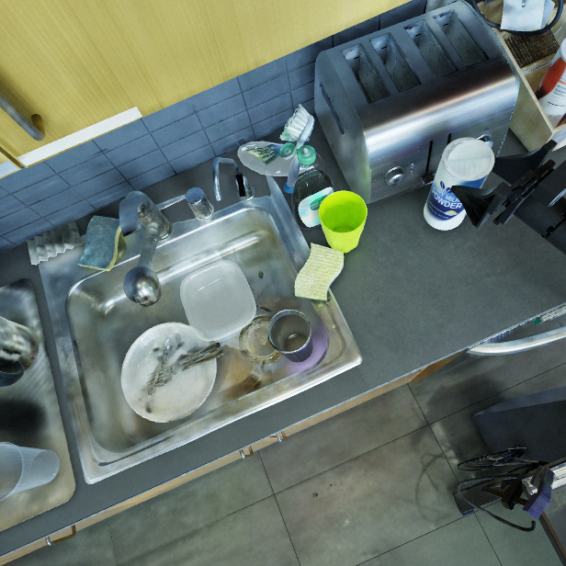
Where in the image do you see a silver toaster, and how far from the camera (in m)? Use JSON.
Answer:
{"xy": [407, 127], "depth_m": 0.722}

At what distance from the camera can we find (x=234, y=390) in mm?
930

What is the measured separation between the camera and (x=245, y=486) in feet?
5.054

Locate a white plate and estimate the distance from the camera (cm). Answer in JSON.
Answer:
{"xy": [201, 379], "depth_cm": 94.1}

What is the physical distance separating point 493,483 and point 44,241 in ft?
3.636

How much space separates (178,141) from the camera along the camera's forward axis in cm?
90.1

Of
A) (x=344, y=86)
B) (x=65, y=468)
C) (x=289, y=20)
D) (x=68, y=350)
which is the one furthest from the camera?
(x=68, y=350)

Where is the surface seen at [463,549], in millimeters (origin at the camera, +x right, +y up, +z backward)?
(586, -863, -1387)

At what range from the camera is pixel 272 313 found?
97.9 cm

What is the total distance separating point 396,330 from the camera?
2.632ft

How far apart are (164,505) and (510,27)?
171.1cm

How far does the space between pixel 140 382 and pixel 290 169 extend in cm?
56.4

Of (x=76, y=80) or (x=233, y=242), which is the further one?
(x=233, y=242)

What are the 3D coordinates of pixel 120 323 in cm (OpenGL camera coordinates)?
(-38.3, -9.7, -102.2)

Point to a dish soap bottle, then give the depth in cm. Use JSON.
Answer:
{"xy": [305, 205], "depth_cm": 79.6}

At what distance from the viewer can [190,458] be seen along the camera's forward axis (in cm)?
77.5

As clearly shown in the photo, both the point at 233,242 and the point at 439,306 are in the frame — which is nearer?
the point at 439,306

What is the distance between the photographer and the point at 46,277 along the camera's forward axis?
3.079ft

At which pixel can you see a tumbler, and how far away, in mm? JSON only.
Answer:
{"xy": [298, 329], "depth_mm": 915}

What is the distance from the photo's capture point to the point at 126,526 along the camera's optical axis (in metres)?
1.550

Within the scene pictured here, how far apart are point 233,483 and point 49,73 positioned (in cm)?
148.6
